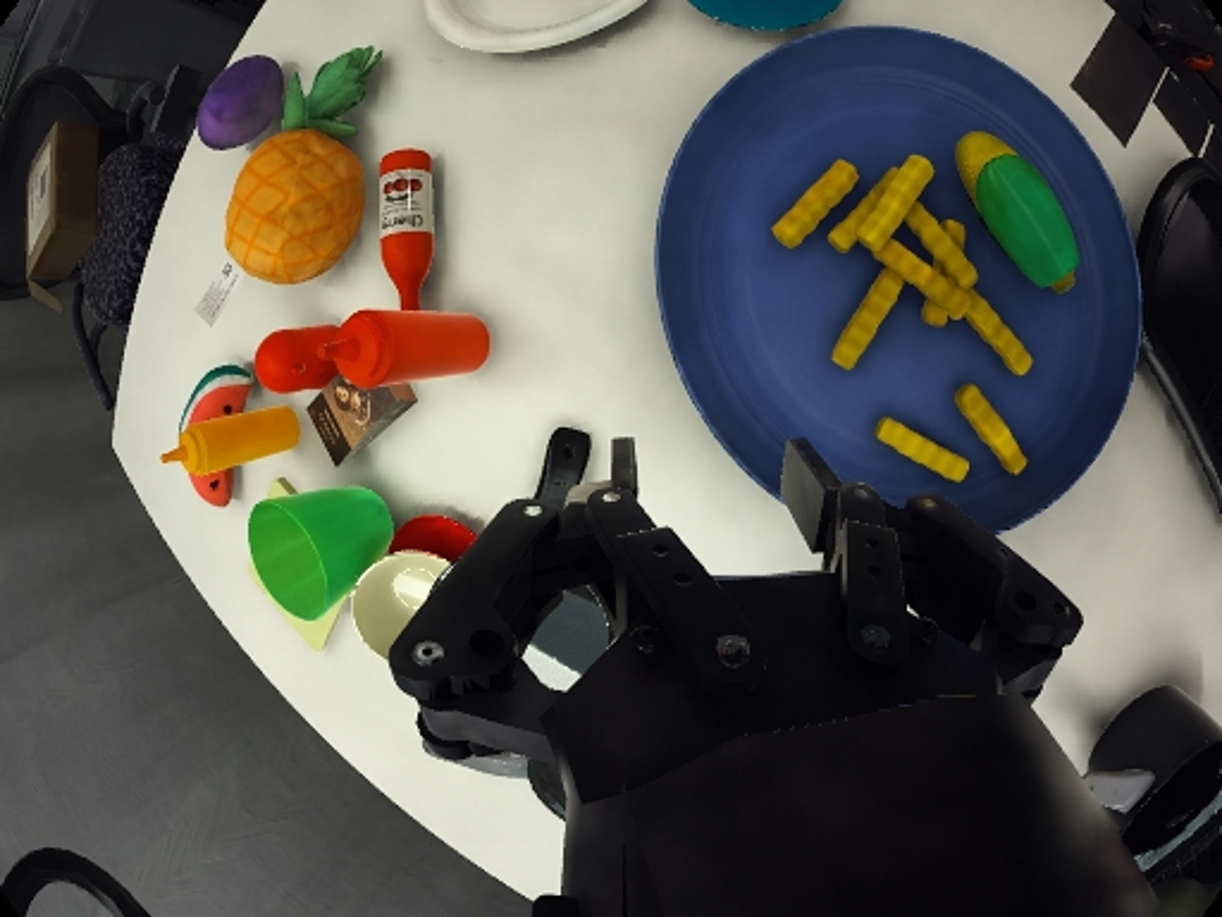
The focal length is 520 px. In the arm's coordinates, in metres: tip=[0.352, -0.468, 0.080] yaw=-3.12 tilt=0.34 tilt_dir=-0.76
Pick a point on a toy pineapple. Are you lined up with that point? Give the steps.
Toy pineapple: pixel (273, 239)
Going straight down, the gripper lands at: (721, 427)
Error right in the image: about -0.244 m
Error up in the image: about 0.110 m
Image right, in the arm's axes = (cos(yaw), sin(yaw)) = (cos(-3.12), sin(-3.12)) = (-1.000, -0.022)
Image up, in the arm's axes = (-sin(yaw), cos(yaw)) = (0.022, -1.000)
Move = error right * image right + error up * image up = -0.244 * (-1.000, -0.022) + 0.110 * (0.022, -1.000) = (0.246, -0.105) m
New position = tip + move = (0.352, -0.468) + (0.246, -0.105) = (0.598, -0.573) m
Length of the move = sqrt(0.246^2 + (-0.105)^2) = 0.267 m
Lined up (within 0.02 m)? 0.267 >= 0.02, so no
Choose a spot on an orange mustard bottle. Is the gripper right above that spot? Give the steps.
Orange mustard bottle: pixel (237, 433)
Going straight down, the gripper lands at: (721, 427)
Error right in the image: about -0.302 m
Error up in the image: about -0.006 m
Image right, in the arm's axes = (cos(yaw), sin(yaw)) = (cos(-3.12), sin(-3.12)) = (-1.000, -0.022)
Image up, in the arm's axes = (-sin(yaw), cos(yaw)) = (0.022, -1.000)
Move = error right * image right + error up * image up = -0.302 * (-1.000, -0.022) + (-0.006) * (0.022, -1.000) = (0.302, 0.013) m
New position = tip + move = (0.352, -0.468) + (0.302, 0.013) = (0.654, -0.455) m
Length of the move = sqrt(0.302^2 + 0.013^2) = 0.302 m
Lined up (within 0.02 m)? 0.302 >= 0.02, so no
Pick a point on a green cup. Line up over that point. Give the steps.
Green cup: pixel (335, 543)
Going straight down, the gripper lands at: (721, 427)
Error right in the image: about -0.204 m
Error up in the image: about -0.066 m
Image right, in the arm's axes = (cos(yaw), sin(yaw)) = (cos(-3.12), sin(-3.12)) = (-1.000, -0.022)
Image up, in the arm's axes = (-sin(yaw), cos(yaw)) = (0.022, -1.000)
Move = error right * image right + error up * image up = -0.204 * (-1.000, -0.022) + (-0.066) * (0.022, -1.000) = (0.203, 0.070) m
New position = tip + move = (0.352, -0.468) + (0.203, 0.070) = (0.555, -0.398) m
Length of the move = sqrt(0.203^2 + 0.070^2) = 0.215 m
Lined up already (within 0.02 m)? 0.215 >= 0.02, so no
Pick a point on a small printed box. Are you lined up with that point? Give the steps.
Small printed box: pixel (344, 419)
Going straight down, the gripper lands at: (721, 427)
Error right in the image: about -0.231 m
Error up in the image: about -0.003 m
Image right, in the arm's axes = (cos(yaw), sin(yaw)) = (cos(-3.12), sin(-3.12)) = (-1.000, -0.022)
Image up, in the arm's axes = (-sin(yaw), cos(yaw)) = (0.022, -1.000)
Move = error right * image right + error up * image up = -0.231 * (-1.000, -0.022) + (-0.003) * (0.022, -1.000) = (0.231, 0.008) m
New position = tip + move = (0.352, -0.468) + (0.231, 0.008) = (0.583, -0.460) m
Length of the move = sqrt(0.231^2 + 0.008^2) = 0.231 m
Lined up (within 0.02 m)? 0.231 >= 0.02, so no
